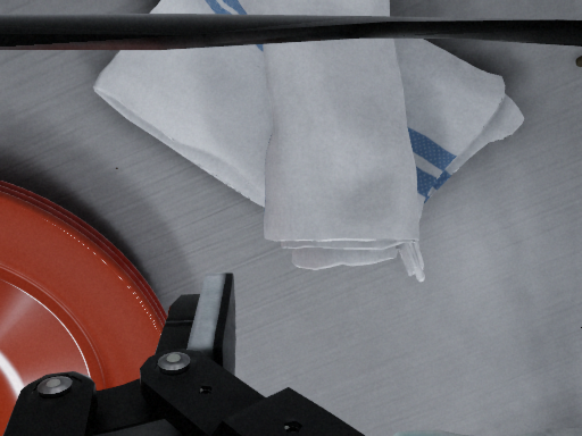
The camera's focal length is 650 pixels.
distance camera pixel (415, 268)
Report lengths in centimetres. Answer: 27.5
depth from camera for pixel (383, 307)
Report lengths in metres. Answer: 0.373
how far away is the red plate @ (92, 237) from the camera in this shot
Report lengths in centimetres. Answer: 32.4
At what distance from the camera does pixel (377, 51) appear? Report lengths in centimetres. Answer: 26.6
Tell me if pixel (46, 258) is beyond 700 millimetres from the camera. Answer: Nope
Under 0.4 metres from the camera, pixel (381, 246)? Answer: Yep
